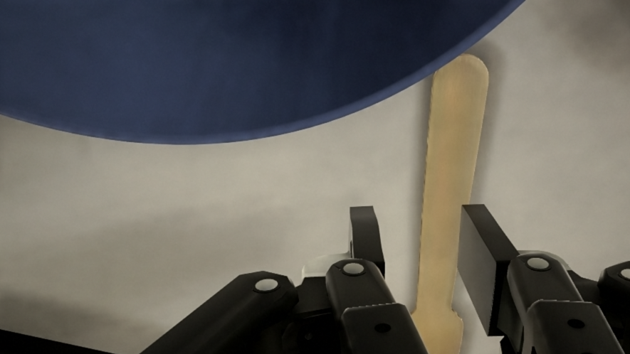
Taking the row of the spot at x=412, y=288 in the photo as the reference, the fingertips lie above it.
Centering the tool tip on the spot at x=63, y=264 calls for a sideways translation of 12.5 centimetres to the left.
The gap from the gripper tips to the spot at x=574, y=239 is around 8.8 centimetres.
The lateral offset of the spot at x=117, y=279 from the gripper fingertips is 10.7 centimetres to the left.
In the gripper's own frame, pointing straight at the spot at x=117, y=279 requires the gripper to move down.
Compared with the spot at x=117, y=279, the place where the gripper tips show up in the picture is higher.
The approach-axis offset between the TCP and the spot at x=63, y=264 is 4.3 centimetres.
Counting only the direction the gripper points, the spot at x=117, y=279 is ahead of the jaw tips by 4.5 centimetres.
